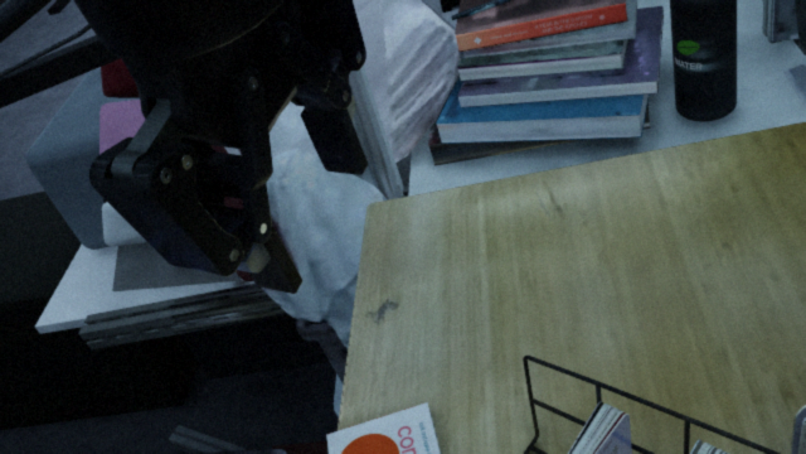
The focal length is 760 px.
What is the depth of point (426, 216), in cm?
95.2
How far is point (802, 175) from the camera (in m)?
0.83
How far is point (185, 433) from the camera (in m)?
1.74
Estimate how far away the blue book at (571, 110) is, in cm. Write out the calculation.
Physical size ≈ 28.0 cm
Edges: (442, 110), (646, 110)
Size in the image = 646 - 442 = 204 px
Depth = focal length * physical size / size in the image = 760 * 28.0 / 204 = 104.3 cm
